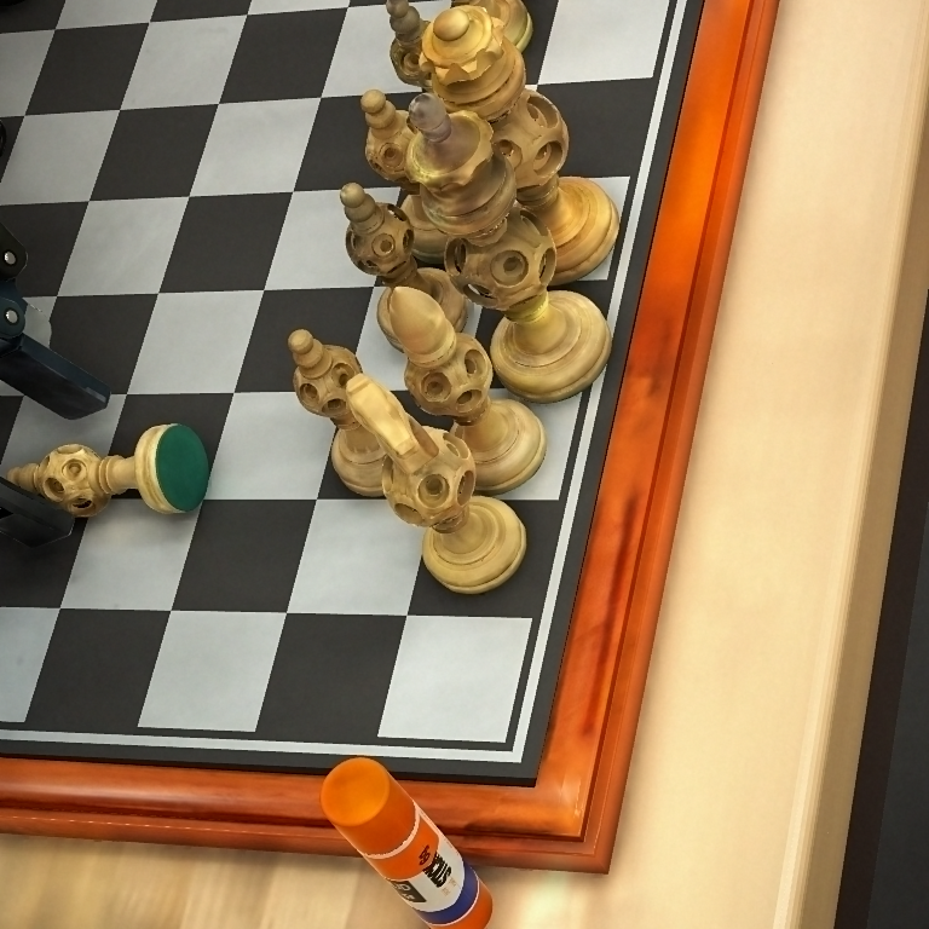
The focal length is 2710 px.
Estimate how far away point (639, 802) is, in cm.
76.1
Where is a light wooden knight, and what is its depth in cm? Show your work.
Pixel: (420, 459)
Edge pixels: (390, 507), (470, 450)
Apparent span = sqrt((470 - 390)^2 + (507 - 450)^2) = 98 px
Real span: about 2.7 cm
Depth = focal length * real span / apparent span = 2710 * 2.7 / 98 = 74.7 cm
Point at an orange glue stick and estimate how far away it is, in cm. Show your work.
Pixel: (434, 899)
Edge pixels: (405, 901), (459, 852)
Apparent span = sqrt((459 - 405)^2 + (901 - 852)^2) = 73 px
Real span: about 2.0 cm
Depth = focal length * real span / apparent span = 2710 * 2.0 / 73 = 74.2 cm
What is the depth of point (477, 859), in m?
0.763
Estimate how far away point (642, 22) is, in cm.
88.7
